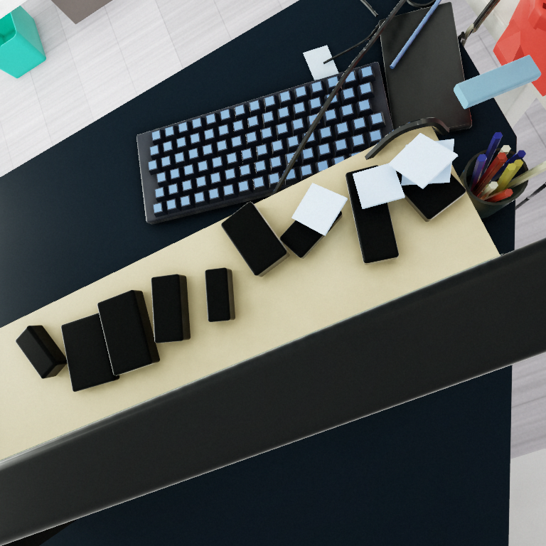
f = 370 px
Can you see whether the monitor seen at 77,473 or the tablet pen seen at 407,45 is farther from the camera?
Of the pair the monitor seen at 77,473 and the tablet pen seen at 407,45, the one farther out is the tablet pen.
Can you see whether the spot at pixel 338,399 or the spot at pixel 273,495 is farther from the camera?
Of the pair the spot at pixel 338,399 and the spot at pixel 273,495, the one farther out is the spot at pixel 273,495.
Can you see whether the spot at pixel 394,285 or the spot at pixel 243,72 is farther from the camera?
Of the pair the spot at pixel 394,285 and the spot at pixel 243,72, the one farther out is the spot at pixel 243,72.
